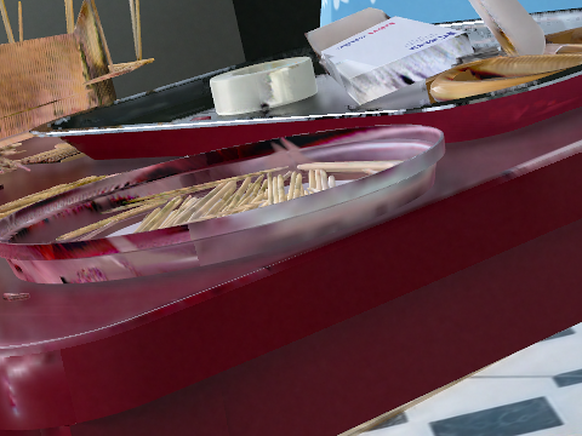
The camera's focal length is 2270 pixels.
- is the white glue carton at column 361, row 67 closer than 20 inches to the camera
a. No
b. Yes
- a
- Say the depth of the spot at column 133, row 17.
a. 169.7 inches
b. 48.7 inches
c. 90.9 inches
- b
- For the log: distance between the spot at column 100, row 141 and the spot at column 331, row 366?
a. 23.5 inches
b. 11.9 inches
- b
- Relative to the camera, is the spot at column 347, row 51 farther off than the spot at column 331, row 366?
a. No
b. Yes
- b
